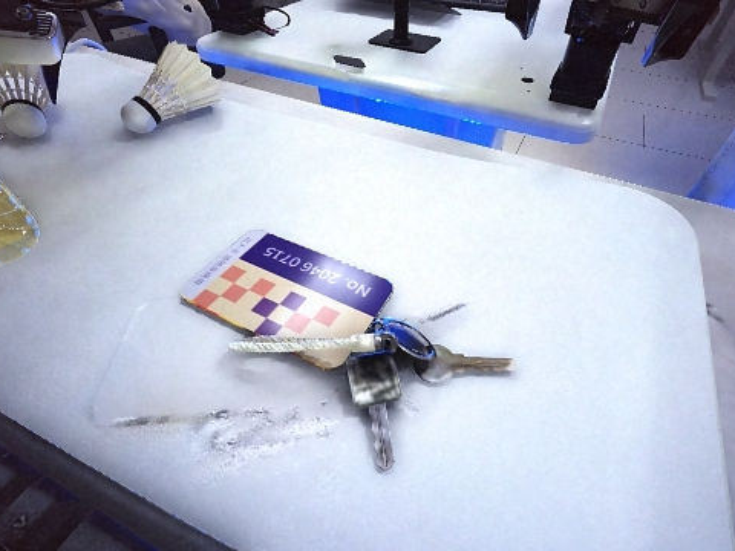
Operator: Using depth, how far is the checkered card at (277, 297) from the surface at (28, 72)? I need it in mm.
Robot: 338 millimeters
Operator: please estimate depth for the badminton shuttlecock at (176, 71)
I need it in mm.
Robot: 345 millimeters
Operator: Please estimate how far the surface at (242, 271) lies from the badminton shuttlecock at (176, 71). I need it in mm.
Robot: 228 millimeters
